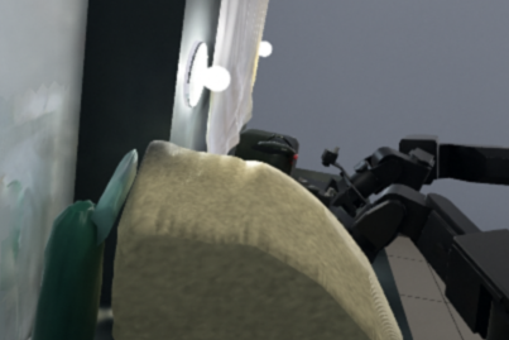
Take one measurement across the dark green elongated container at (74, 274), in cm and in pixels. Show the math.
Real size ≈ 7.1 cm
Edge pixels: (42, 266), (102, 281)
Apparent size = √((102 - 42)² + (281 - 266)²) = 62 px
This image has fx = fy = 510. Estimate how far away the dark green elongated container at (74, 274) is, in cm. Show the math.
Distance = focal length · real size / apparent size = 510 · 7.1 / 62 = 58.4 cm
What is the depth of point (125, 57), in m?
0.690
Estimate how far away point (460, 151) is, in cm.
123.4
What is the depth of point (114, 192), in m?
0.587
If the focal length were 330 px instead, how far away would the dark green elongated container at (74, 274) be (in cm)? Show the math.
Distance = focal length · real size / apparent size = 330 · 7.1 / 62 = 37.8 cm
